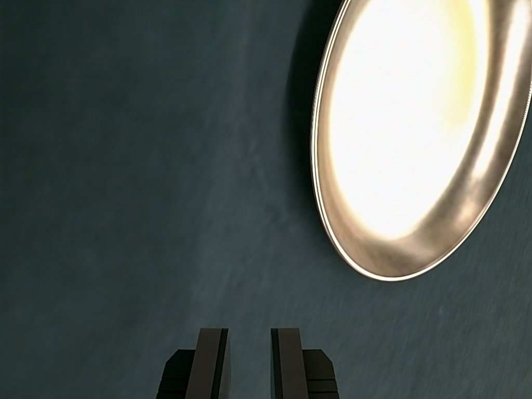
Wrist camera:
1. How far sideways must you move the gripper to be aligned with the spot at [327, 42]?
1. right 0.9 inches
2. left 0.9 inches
1
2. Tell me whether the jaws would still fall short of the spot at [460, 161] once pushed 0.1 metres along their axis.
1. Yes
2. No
1
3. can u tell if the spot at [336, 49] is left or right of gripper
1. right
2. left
1
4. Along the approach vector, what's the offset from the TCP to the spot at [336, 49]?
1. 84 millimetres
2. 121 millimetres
1
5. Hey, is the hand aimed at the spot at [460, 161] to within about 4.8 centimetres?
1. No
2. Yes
1
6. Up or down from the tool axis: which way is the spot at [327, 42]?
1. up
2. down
1
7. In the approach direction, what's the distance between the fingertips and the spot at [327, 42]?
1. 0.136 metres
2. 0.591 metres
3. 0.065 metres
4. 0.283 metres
3
